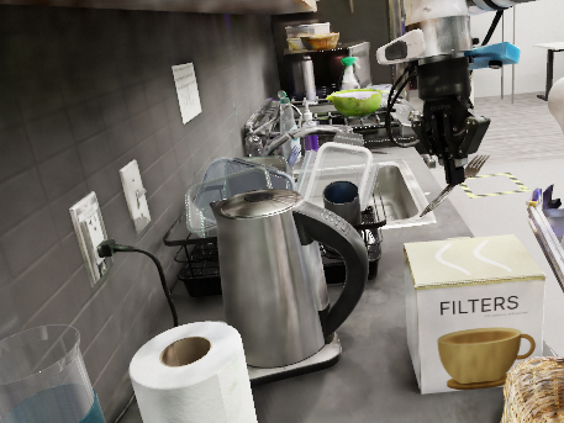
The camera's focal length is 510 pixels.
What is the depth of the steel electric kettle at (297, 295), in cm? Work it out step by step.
Actual size ≈ 23.9 cm
Endpoints: (283, 188), (306, 358)
Size in pixels = √((306 - 283)² + (358 - 188)²) = 172 px
Depth = focal length × actual size / size in pixels = 510 × 23.9 / 172 = 70.9 cm
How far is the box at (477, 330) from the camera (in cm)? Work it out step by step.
Actual size ≈ 19.3 cm
Endpoints: (473, 238), (481, 388)
Size in pixels = √((481 - 473)² + (388 - 238)²) = 150 px
Depth = focal length × actual size / size in pixels = 510 × 19.3 / 150 = 65.6 cm
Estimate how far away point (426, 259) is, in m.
0.66
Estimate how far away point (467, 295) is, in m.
0.61
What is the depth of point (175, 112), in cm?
111.2
